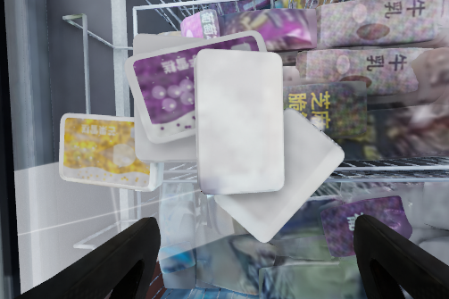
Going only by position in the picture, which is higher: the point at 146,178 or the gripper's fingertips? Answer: In the picture, the point at 146,178 appears higher than the gripper's fingertips.
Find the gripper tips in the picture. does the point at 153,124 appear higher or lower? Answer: The point at 153,124 is higher in the picture.
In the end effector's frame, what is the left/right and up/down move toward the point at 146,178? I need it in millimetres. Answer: Move the gripper 88 millimetres to the left and 37 millimetres down.
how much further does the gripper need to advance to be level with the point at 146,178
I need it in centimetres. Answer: Approximately 8.2 centimetres.
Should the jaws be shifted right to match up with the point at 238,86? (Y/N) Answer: N
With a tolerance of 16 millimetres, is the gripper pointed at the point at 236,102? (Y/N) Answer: N
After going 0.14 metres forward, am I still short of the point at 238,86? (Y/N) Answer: N
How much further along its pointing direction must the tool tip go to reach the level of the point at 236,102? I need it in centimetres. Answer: It's 7.5 centimetres.
